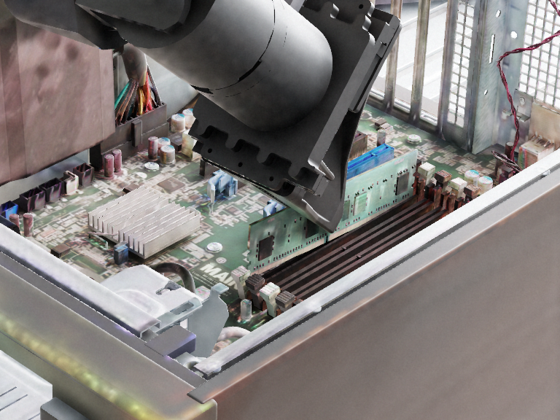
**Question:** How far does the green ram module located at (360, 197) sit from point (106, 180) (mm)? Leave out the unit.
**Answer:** 149

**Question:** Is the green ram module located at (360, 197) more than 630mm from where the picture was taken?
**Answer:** yes

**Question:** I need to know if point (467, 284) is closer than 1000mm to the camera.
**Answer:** yes

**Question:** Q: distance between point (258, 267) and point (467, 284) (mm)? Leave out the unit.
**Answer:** 220

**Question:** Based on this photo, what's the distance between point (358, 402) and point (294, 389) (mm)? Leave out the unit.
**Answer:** 44

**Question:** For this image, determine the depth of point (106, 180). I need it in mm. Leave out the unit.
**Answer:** 990

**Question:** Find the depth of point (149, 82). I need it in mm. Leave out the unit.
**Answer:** 1031

